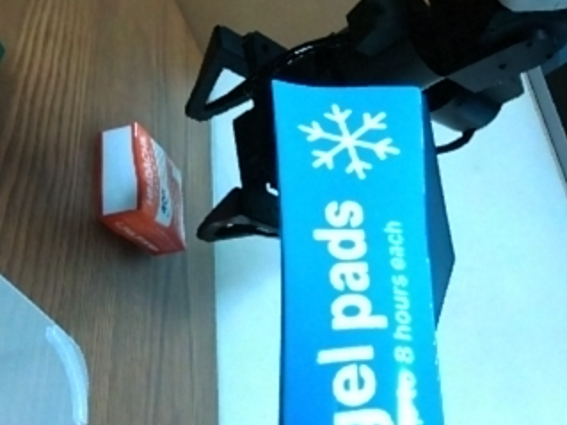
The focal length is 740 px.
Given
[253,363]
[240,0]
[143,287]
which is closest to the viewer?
[143,287]

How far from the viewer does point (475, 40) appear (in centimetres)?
39.0

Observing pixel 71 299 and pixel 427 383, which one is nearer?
pixel 427 383

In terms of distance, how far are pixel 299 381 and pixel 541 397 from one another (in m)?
0.57

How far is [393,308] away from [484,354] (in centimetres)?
58.0

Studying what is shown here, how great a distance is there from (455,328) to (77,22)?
0.41m

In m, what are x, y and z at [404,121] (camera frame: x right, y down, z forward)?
(0.019, -0.014, 0.119)

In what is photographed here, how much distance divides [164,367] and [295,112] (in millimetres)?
486

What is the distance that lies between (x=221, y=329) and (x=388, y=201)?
2.093 ft

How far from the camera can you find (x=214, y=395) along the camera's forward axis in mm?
676

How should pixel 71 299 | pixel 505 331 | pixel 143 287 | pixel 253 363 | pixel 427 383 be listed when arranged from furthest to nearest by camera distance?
pixel 253 363
pixel 505 331
pixel 143 287
pixel 71 299
pixel 427 383

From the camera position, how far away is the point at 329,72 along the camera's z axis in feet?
1.47

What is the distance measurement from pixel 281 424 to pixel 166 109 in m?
0.67

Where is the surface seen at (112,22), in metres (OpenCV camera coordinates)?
(-0.144, -0.159, 0.650)

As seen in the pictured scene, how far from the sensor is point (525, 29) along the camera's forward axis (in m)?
0.38

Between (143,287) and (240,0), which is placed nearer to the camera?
(143,287)

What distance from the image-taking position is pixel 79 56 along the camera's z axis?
1.843 feet

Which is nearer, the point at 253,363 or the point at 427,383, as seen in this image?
the point at 427,383

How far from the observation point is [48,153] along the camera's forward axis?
18.76 inches

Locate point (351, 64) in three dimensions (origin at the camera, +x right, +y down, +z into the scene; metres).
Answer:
(0.040, -0.086, 0.441)

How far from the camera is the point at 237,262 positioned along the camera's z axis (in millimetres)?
773

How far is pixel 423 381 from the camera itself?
0.09 meters

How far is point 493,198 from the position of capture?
0.73m
